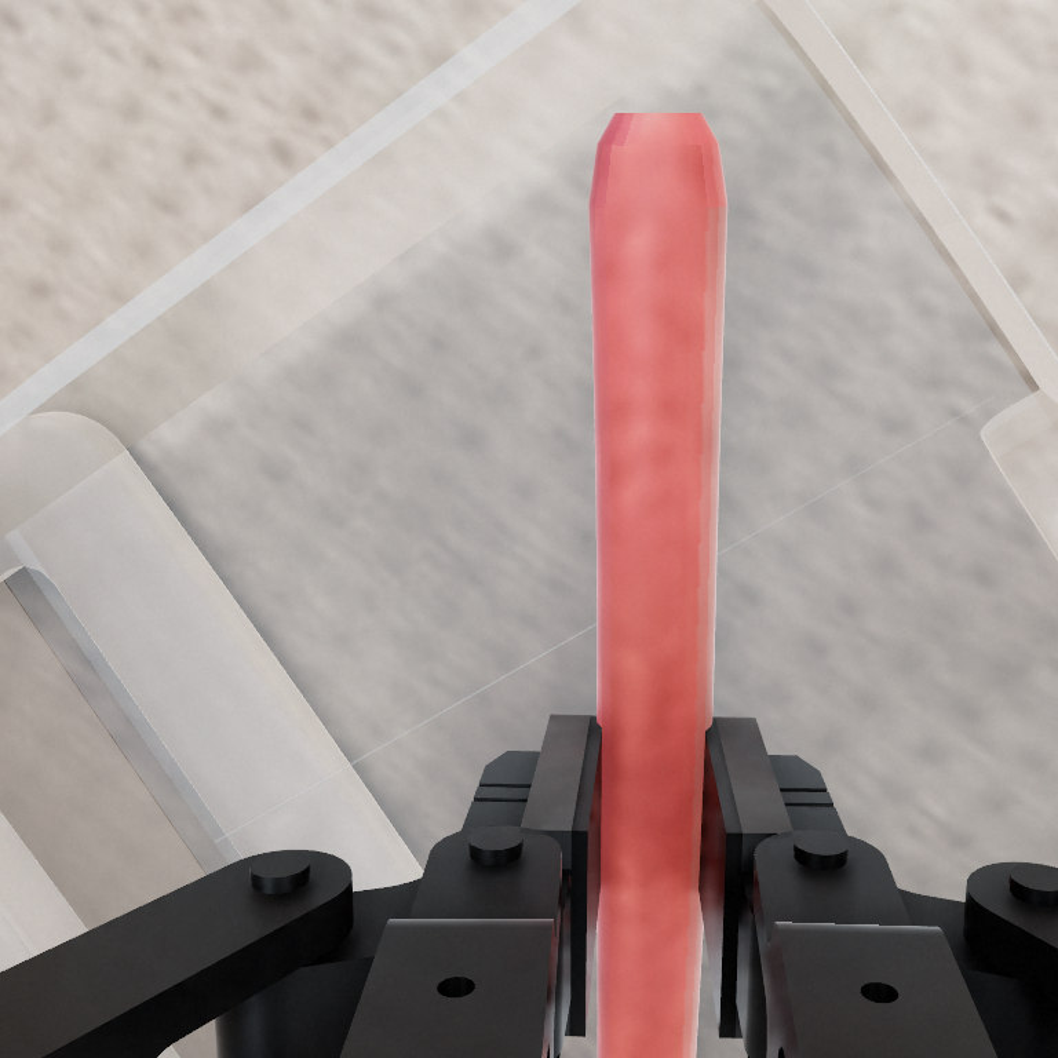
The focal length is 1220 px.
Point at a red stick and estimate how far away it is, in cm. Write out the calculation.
Position in the image: (672, 649)
Endpoints: (596, 585), (716, 585)
Size in pixels = 716 - 596 = 120 px
Physical size ≈ 1.4 cm
Depth = focal length · physical size / size in pixels = 1220 · 1.4 / 120 = 14.2 cm
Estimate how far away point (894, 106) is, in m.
0.16
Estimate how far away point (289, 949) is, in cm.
9.8
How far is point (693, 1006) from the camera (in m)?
0.16
